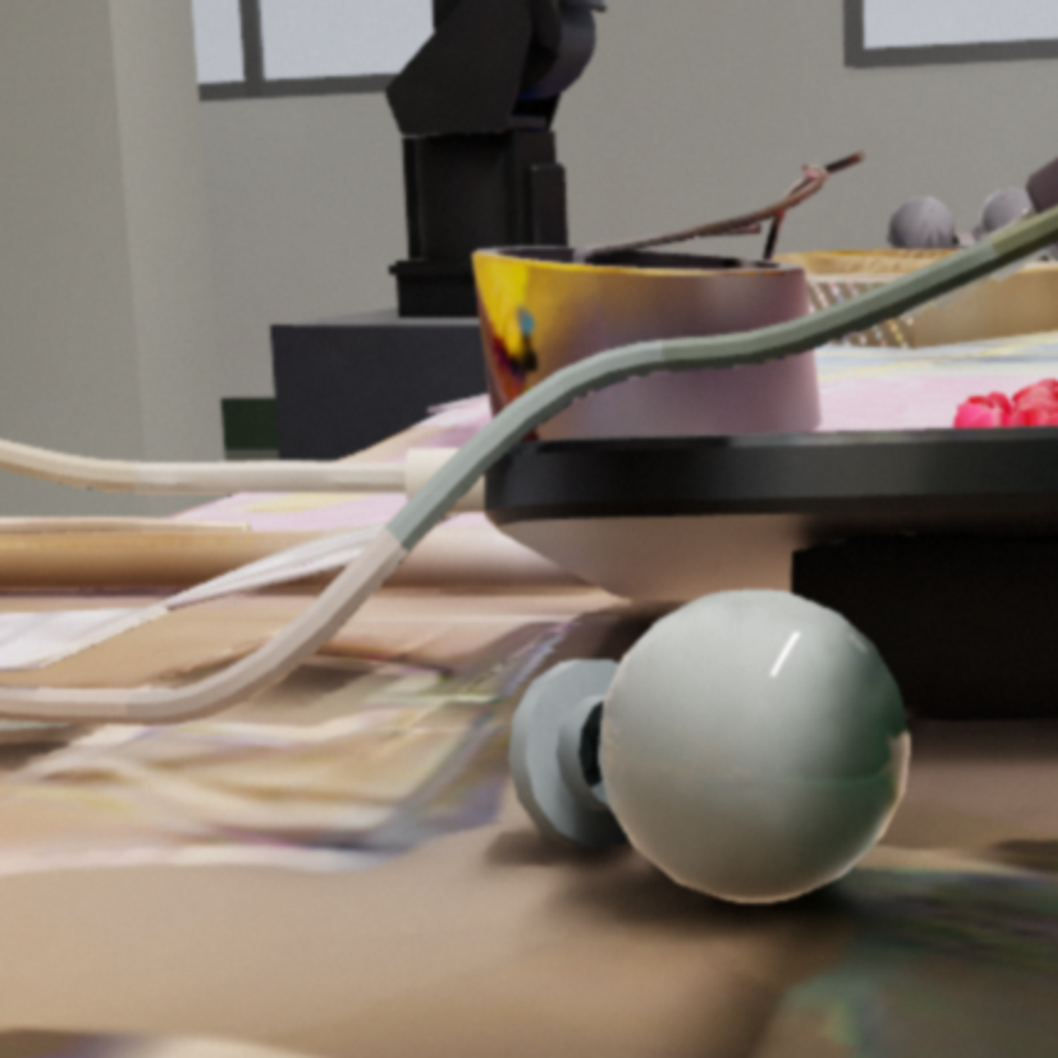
Query: open gripper how much for the small grey ball near [763, 778]? In centimetres, please.
Result: 2.5 cm.
Query: Which is farther away in this picture, the tan cylinder near [30, 559] or the small grey ball near [763, 778]?
Result: The tan cylinder.
